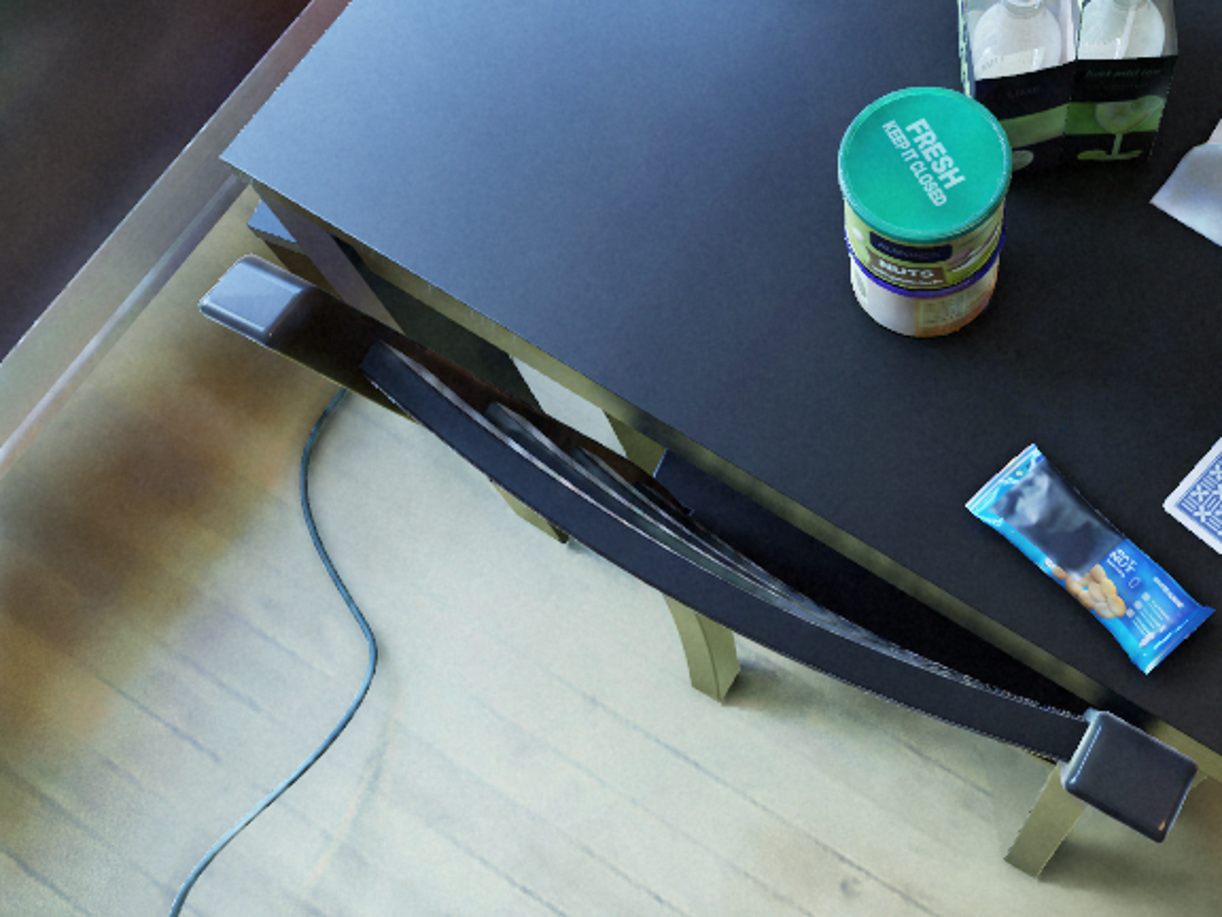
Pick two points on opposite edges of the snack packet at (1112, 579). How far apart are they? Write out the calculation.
Physical size: about 13.3 cm
Opposite edges: (998, 473), (1181, 643)
Size in pixels = sqrt((1181 - 998)^2 + (643 - 473)^2) = 250 px
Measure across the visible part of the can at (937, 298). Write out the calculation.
Physical size: about 7.7 cm
Opposite edges: (857, 298), (992, 298)
Size in pixels = 992 - 857 = 135 px
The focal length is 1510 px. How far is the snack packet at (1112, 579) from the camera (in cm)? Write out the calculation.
Depth = focal length * physical size / size in pixels = 1510 * 13.3 / 250 = 80.3 cm
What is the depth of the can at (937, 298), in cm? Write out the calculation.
Depth = focal length * physical size / size in pixels = 1510 * 7.7 / 135 = 86.1 cm
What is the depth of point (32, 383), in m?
1.681
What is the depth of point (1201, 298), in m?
0.869
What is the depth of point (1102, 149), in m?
0.885
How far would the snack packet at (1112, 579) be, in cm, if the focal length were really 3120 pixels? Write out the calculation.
Depth = focal length * physical size / size in pixels = 3120 * 13.3 / 250 = 166.0 cm
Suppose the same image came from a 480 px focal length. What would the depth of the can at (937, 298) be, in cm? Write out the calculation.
Depth = focal length * physical size / size in pixels = 480 * 7.7 / 135 = 27.4 cm
